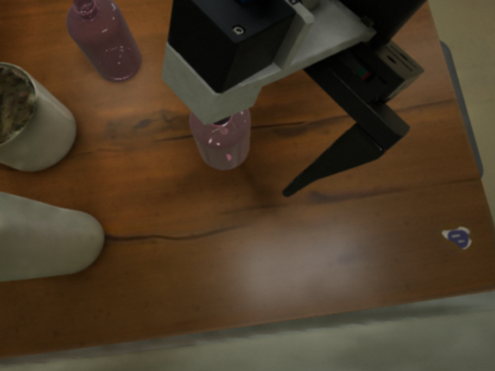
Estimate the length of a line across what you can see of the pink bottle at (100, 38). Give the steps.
Real size: about 6.4 cm
Opposite edges: (82, 52), (125, 20)
Size in the image = sqrt((125 - 82)^2 + (52 - 20)^2) = 54 px
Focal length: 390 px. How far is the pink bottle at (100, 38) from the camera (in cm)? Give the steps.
Distance = focal length * real size / size in the image = 390 * 6.4 / 54 = 46.2 cm
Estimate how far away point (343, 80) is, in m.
0.181
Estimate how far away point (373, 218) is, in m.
0.473
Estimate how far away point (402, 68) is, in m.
0.184
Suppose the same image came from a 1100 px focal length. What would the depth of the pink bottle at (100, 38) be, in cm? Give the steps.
Distance = focal length * real size / size in the image = 1100 * 6.4 / 54 = 130.4 cm
